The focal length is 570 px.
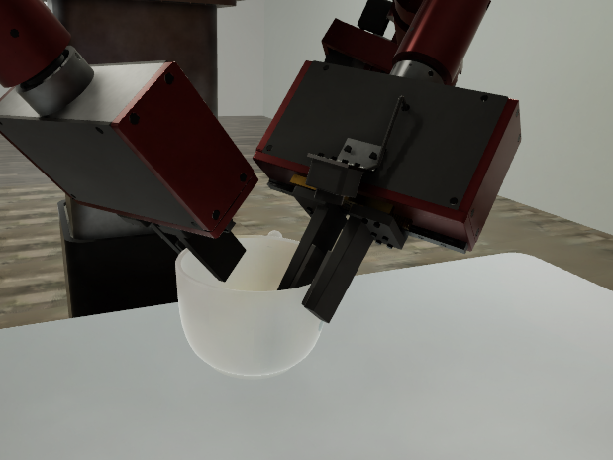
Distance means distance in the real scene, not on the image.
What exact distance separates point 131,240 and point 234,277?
18.8cm

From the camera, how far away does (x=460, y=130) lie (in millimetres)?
329

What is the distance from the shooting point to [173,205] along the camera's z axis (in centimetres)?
29.3

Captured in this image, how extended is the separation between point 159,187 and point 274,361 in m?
0.13

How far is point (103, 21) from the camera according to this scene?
1.636ft

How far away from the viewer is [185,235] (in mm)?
335

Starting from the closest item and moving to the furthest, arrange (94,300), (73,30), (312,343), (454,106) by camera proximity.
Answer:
(454,106) < (312,343) < (73,30) < (94,300)

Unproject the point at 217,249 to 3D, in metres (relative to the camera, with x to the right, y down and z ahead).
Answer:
(-0.060, 0.013, 0.381)

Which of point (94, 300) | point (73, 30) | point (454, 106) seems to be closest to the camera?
point (454, 106)

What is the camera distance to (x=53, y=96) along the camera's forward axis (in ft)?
0.93

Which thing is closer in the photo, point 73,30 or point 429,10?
point 429,10

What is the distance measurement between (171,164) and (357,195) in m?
0.12

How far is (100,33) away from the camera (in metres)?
0.50

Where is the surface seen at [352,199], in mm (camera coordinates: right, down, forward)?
(28, -18, 342)

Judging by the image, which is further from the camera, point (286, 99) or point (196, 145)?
point (286, 99)

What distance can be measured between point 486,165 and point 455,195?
25 mm

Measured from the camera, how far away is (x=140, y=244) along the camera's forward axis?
22.23 inches

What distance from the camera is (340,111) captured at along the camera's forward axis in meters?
0.37

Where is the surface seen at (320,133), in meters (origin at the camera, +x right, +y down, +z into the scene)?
(0.009, -0.062, 0.366)

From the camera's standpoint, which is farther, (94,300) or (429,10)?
(94,300)

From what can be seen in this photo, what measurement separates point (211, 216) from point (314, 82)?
0.462ft

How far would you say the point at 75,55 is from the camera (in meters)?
0.29

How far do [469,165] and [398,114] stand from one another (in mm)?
59
